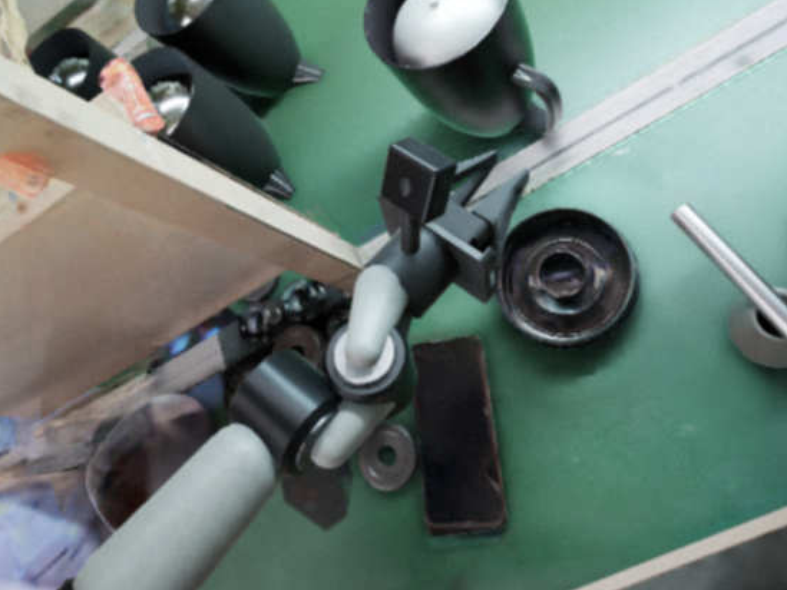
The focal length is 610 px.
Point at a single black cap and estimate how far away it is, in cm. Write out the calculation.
Pixel: (568, 301)
Edge pixels: (541, 345), (594, 212)
Apparent size = √((594 - 541)² + (345 - 212)²) = 143 px
Physical size ≈ 12.9 cm
Distance from the camera = focal length × physical size / apparent size = 610 × 12.9 / 143 = 55.0 cm
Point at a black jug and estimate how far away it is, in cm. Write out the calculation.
Pixel: (475, 13)
Edge pixels: (394, 75), (526, 21)
Apparent size = √((526 - 394)² + (75 - 21)²) = 143 px
Physical size ≈ 12.1 cm
Distance from the camera = focal length × physical size / apparent size = 610 × 12.1 / 143 = 51.6 cm
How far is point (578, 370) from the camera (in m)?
0.540
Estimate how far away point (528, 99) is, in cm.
58.8
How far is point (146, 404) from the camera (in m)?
0.699
